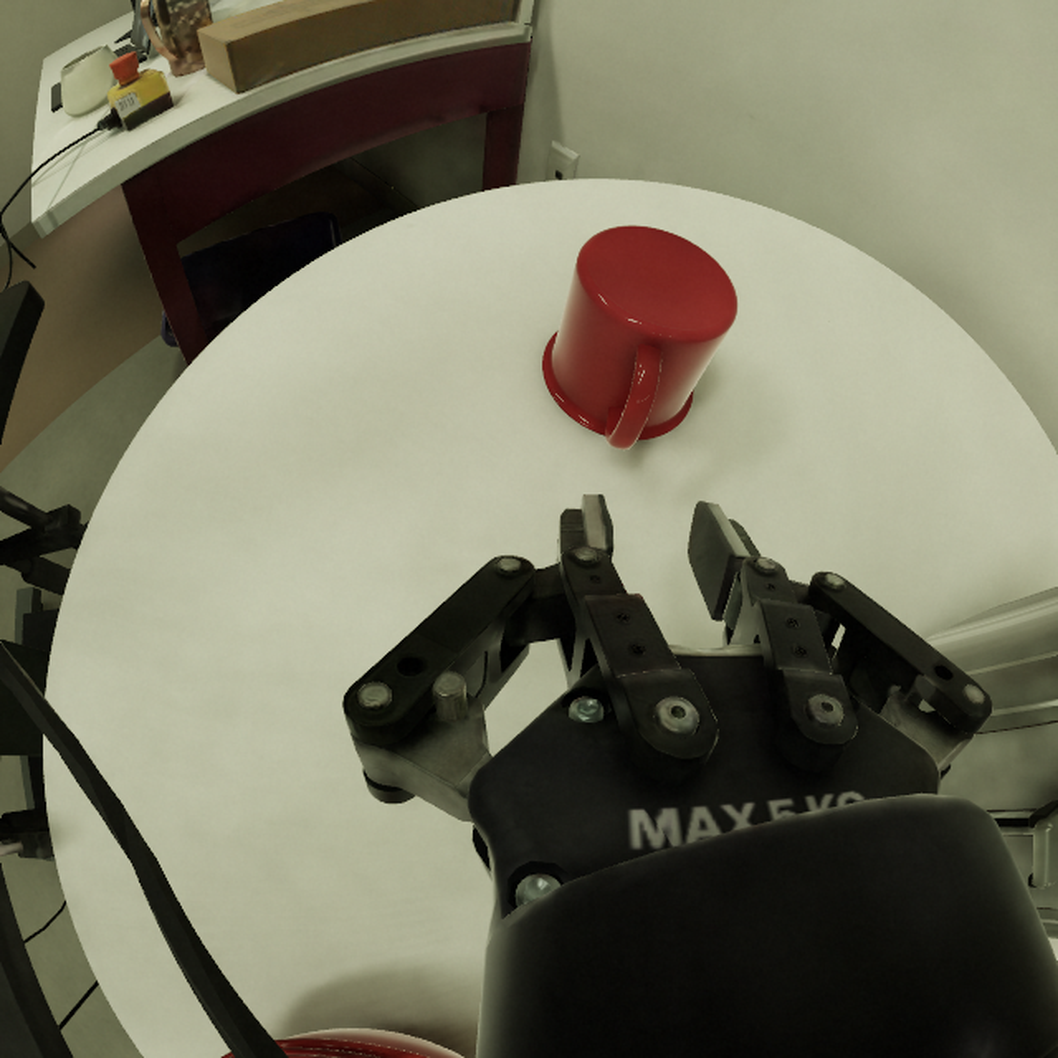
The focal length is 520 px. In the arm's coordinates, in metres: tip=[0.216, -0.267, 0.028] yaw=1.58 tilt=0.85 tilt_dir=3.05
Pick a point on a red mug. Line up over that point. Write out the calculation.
Red mug: pixel (678, 314)
Going straight down, the gripper lands at: (591, 584)
Gap right in the picture ≈ 0.021 m
Gap up in the picture ≈ 0.101 m
Picture right, in the arm's axes = (cos(yaw), sin(yaw)) = (cos(1.58), sin(1.58)) = (-0.009, 1.000)
Picture up, in the arm's axes = (-sin(yaw), cos(yaw)) = (-1.000, -0.009)
Move = gap right * picture right + gap up * picture up = 0.021 * (-0.009, 1.000) + 0.101 * (-1.000, -0.009) = (-0.101, 0.020) m
New position = tip + move = (0.216, -0.267) + (-0.101, 0.020) = (0.115, -0.247) m
Length of the move = sqrt((-0.101)^2 + 0.020^2) = 0.103 m
Already lined up (within 0.02 m)? 0.103 >= 0.02, so no
